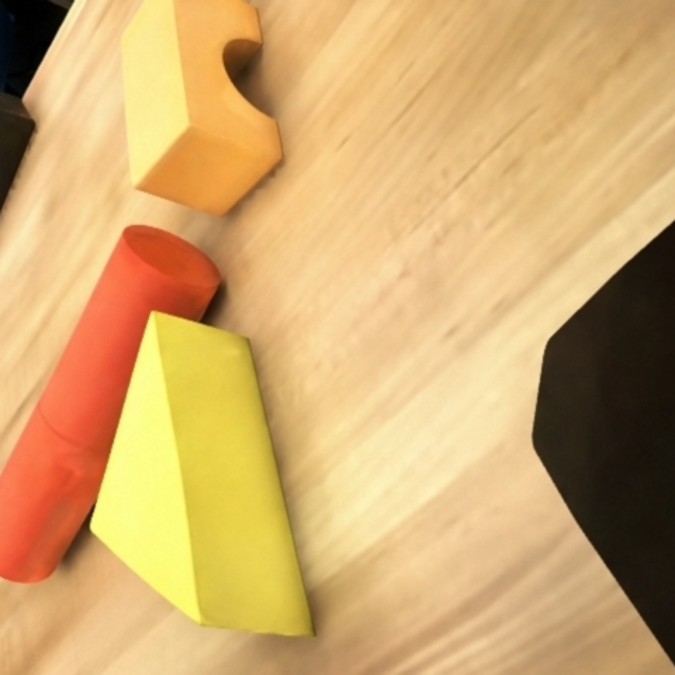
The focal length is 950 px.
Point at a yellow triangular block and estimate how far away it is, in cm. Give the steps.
Location: (158, 504)
Endpoints: (95, 505), (277, 464)
Span in pixels = √((277 - 95)² + (505 - 464)²) = 187 px
True span ≈ 5.9 cm
Depth = focal length · true span / span in pixels = 950 · 5.9 / 187 = 30.0 cm
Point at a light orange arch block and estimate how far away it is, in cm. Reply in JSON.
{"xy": [191, 45], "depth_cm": 32.7}
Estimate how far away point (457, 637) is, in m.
0.224
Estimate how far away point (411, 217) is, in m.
0.267
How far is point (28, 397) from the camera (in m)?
0.475
